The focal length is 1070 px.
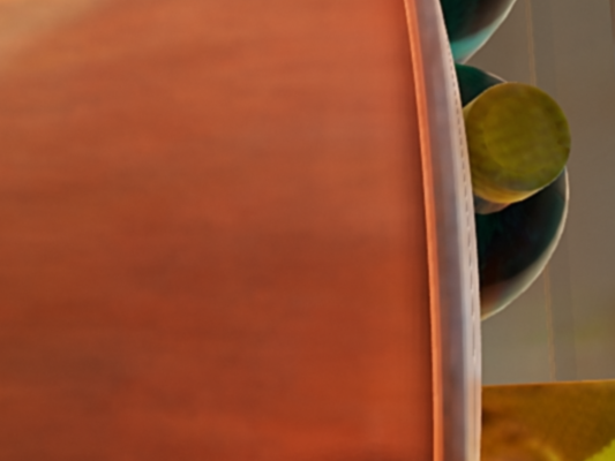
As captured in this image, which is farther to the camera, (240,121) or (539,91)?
(539,91)

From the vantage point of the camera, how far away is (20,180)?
0.555 ft

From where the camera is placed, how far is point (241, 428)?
15.9cm

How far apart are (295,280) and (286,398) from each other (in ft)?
0.057

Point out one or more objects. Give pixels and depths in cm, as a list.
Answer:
- peach-pink rounded container (76, 284): 16.3 cm

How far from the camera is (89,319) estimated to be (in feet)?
0.532

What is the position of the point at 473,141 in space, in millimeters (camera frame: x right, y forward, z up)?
(43, 274, 23)

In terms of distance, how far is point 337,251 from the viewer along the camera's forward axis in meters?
0.158

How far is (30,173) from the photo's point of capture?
0.555 feet

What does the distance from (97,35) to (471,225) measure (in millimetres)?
70

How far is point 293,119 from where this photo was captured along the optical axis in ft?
0.540

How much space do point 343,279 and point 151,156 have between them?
0.035 meters

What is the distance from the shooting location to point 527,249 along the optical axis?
0.318 meters

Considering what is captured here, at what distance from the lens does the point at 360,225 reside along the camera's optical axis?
0.158 meters

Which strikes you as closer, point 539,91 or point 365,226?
point 365,226

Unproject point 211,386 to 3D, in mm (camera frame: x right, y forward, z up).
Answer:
(-14, 159, -23)

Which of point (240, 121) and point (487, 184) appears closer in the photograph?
point (240, 121)

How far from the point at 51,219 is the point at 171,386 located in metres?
0.032
